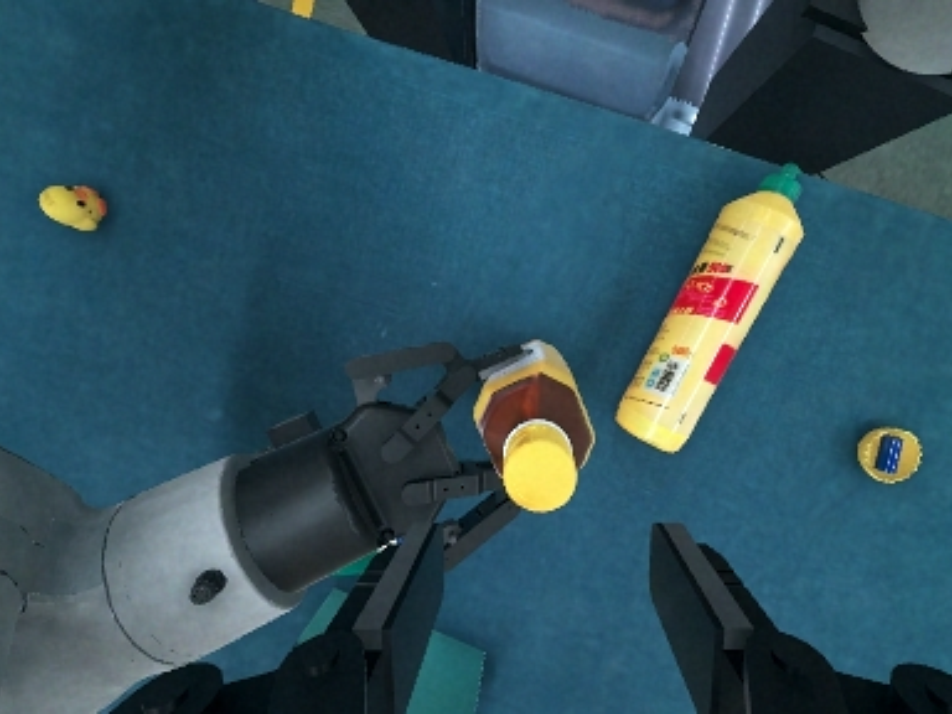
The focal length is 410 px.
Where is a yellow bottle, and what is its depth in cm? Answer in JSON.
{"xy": [774, 229], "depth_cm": 28.6}
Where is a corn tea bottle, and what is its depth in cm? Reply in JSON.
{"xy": [529, 390], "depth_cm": 19.4}
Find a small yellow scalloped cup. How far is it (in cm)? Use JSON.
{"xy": [913, 457], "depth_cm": 35.1}
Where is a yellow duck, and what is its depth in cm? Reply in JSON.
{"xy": [65, 199], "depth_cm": 31.9}
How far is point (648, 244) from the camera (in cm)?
34.4
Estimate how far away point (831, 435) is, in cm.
36.5
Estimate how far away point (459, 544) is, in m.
0.244
